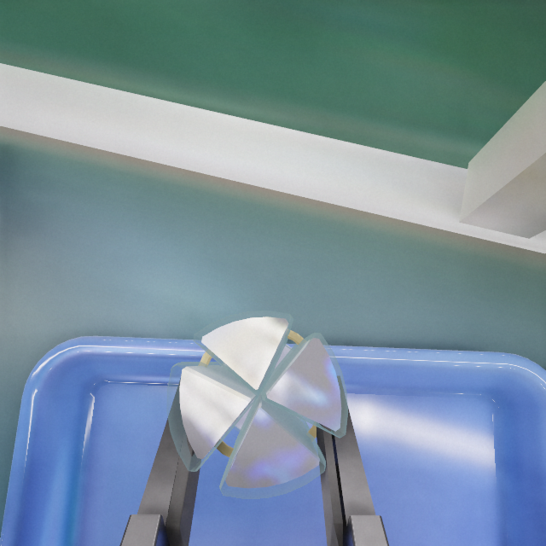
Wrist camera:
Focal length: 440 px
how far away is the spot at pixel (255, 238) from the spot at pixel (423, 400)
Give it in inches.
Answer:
4.9 inches.
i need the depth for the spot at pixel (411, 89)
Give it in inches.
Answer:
15.0 inches.
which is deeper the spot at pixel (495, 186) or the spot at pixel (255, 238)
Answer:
The spot at pixel (255, 238).
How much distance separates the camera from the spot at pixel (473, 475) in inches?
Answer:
8.7 inches.
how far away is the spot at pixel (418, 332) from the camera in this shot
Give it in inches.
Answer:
9.4 inches.
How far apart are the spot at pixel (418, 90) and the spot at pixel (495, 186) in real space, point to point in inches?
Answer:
8.1 inches.
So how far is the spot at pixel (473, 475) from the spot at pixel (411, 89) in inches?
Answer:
12.1 inches.
